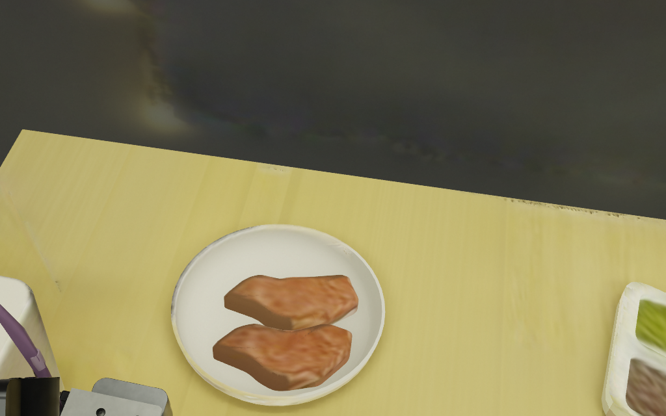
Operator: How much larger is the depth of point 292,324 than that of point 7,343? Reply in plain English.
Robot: With point 7,343 set to zero depth, point 292,324 sits at 0.195 m.
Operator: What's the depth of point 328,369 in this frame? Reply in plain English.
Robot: Relative to the camera, point 328,369 sits at a depth of 0.832 m.
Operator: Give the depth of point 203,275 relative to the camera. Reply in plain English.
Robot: Point 203,275 appears at a camera distance of 0.909 m.
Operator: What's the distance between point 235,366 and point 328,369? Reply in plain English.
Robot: The segment joining point 235,366 and point 328,369 has a length of 0.090 m.
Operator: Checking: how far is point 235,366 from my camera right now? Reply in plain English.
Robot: Point 235,366 appears at a camera distance of 0.844 m.
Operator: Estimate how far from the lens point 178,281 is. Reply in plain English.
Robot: Seen from the camera, point 178,281 lies at a depth of 0.874 m.
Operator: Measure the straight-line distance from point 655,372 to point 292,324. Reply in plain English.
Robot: The distance of point 655,372 from point 292,324 is about 0.355 m.
